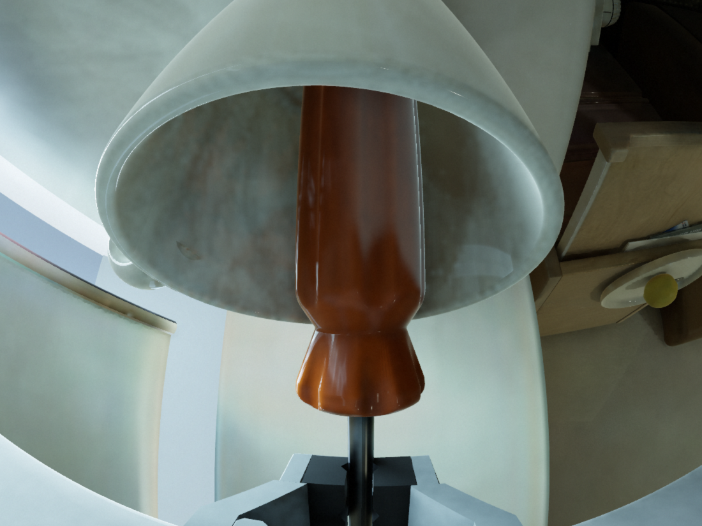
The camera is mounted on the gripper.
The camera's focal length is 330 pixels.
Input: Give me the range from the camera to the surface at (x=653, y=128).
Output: approximately 0.212 m
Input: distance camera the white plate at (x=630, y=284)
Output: approximately 0.475 m
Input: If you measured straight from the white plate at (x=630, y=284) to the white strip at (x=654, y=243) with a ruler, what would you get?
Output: approximately 0.112 m
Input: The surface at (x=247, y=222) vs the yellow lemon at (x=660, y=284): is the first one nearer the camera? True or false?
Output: true
